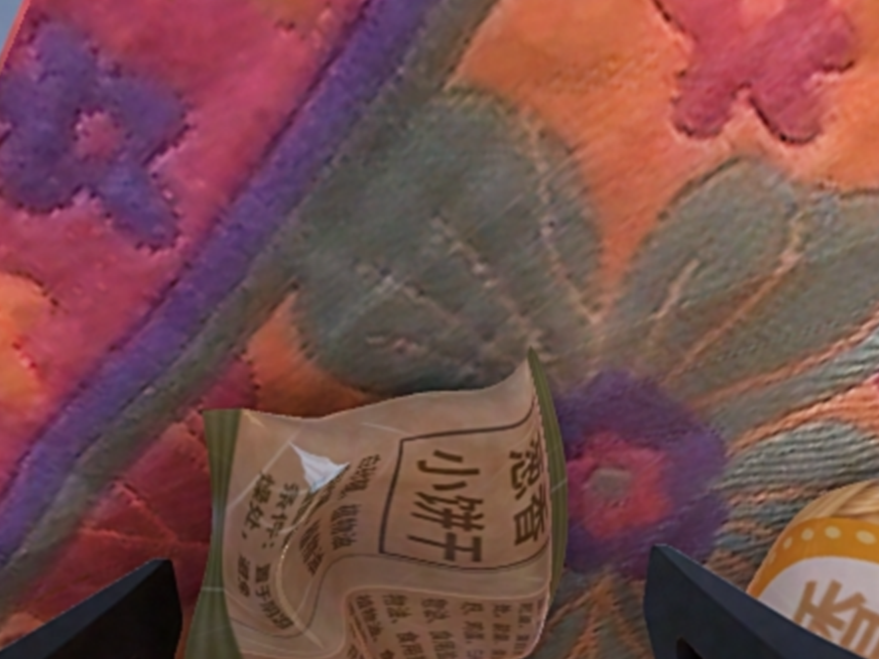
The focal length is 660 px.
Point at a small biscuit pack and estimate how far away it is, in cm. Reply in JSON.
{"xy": [407, 509], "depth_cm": 9.8}
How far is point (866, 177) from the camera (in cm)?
10.3
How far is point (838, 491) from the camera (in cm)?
12.4
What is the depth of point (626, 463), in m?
0.123
